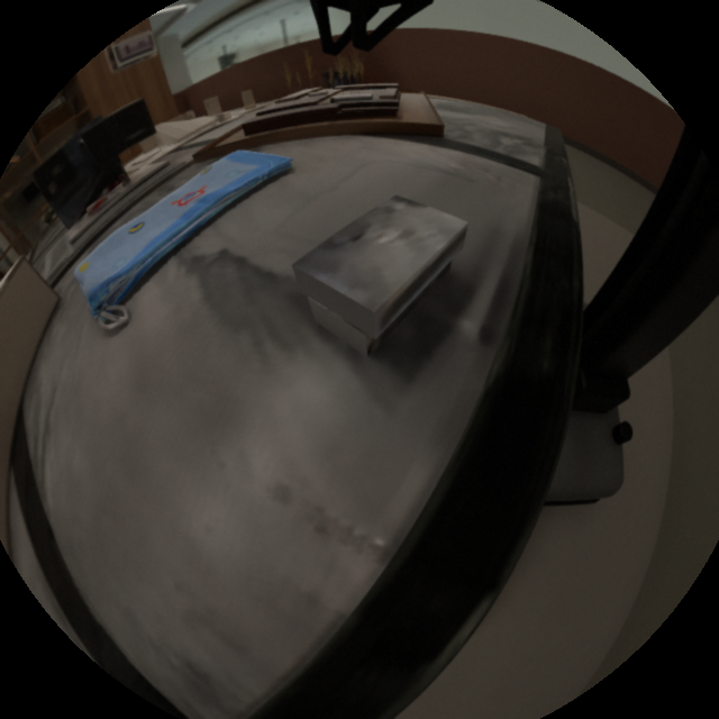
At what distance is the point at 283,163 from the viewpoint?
0.795 ft

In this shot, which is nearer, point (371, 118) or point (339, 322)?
point (339, 322)

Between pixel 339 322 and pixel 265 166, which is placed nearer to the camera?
pixel 339 322

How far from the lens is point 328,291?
107 mm

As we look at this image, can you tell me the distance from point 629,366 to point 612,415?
152 mm

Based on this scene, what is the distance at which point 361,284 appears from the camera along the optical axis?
102 millimetres

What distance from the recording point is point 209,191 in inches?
8.55

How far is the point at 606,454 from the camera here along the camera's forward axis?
344mm

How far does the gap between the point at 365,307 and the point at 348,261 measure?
1.05 inches

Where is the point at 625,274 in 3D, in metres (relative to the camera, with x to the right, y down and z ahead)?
(0.365, -0.117, 0.243)

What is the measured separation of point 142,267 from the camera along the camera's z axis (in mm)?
174

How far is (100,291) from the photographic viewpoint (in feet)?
0.498

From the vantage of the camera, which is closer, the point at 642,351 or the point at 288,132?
the point at 642,351

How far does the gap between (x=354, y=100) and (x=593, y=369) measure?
0.630 m

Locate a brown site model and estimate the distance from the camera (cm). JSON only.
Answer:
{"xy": [279, 124], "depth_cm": 36.3}

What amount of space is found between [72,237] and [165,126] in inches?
26.67

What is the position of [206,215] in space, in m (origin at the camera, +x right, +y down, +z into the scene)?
(-0.142, -0.134, 0.206)

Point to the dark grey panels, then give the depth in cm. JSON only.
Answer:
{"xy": [101, 185], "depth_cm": 36.7}

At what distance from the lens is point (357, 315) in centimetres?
10.5

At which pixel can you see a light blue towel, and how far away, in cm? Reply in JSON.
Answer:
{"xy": [166, 225], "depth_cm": 20.1}
